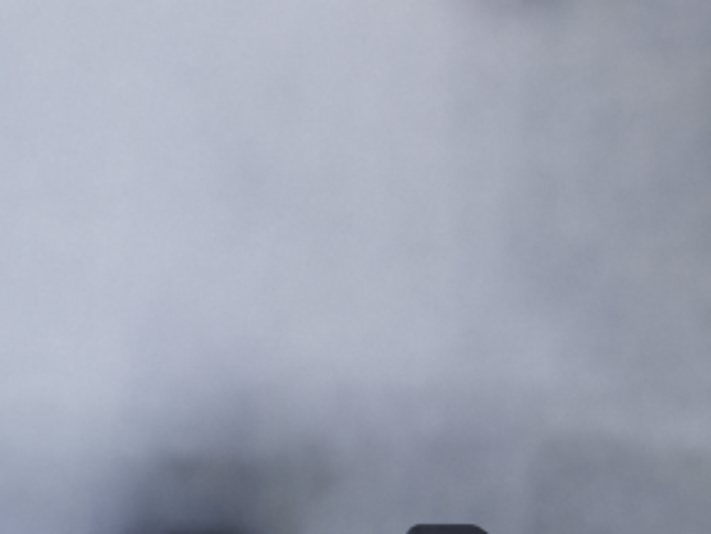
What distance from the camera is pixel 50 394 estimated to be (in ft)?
0.369

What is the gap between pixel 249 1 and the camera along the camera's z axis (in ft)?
0.394

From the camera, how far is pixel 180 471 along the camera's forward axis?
11.2 cm

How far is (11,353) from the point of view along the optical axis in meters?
0.113

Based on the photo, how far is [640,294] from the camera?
0.118m

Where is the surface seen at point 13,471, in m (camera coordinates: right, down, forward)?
(-0.027, 0.016, 0.111)

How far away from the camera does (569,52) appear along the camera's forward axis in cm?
12.2

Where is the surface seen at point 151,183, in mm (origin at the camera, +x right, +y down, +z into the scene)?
(-17, -7, 116)

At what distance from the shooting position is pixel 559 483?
11.5cm

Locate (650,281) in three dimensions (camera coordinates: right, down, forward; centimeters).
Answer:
(2.4, 0.1, 11.8)

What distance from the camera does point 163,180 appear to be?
0.117 m

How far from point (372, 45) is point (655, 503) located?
44 mm

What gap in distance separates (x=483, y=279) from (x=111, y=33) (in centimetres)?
3.7

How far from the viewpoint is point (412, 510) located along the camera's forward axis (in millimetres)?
113
